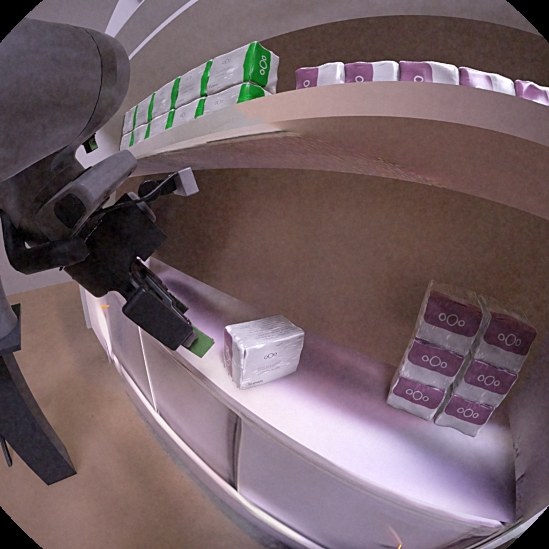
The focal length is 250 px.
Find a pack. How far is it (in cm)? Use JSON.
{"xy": [258, 340], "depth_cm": 30.5}
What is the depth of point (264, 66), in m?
0.265
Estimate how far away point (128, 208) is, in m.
0.182
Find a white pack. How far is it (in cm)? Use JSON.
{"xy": [263, 71], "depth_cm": 26.7}
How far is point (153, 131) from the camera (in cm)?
42.0
